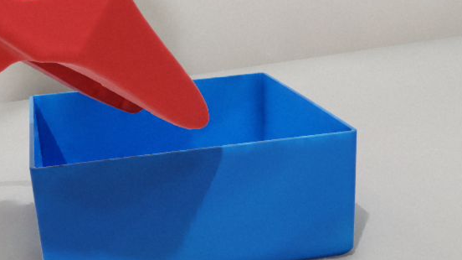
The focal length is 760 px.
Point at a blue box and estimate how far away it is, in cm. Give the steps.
Position in the image: (182, 193)
Edge pixels: (33, 197), (356, 164)
Apparent size = sqrt((356 - 33)^2 + (197 - 164)^2) = 325 px
True size ≈ 10.6 cm
Distance from the camera = focal length * true size / apparent size = 760 * 10.6 / 325 = 24.8 cm
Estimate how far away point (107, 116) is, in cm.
34.3
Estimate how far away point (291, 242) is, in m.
0.259
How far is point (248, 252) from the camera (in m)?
0.257
